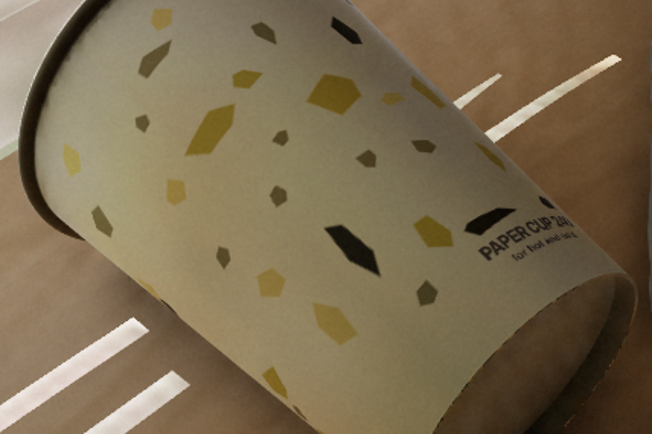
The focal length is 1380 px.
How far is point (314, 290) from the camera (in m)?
0.249
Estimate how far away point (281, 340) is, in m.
0.256
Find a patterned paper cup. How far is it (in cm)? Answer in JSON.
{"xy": [415, 220], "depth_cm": 24.6}
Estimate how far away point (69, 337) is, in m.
0.316
